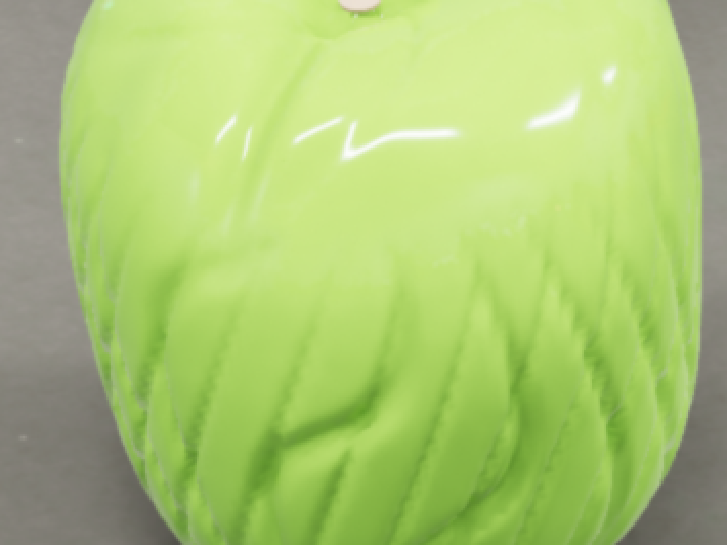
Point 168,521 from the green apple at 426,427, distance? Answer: 0.04 m
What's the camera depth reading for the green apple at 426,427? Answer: 0.60 m
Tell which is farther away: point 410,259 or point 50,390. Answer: point 50,390
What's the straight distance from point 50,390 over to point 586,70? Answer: 0.11 m
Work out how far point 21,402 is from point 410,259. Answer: 0.10 m
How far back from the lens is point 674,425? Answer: 0.62 m
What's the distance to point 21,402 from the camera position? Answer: 0.68 m
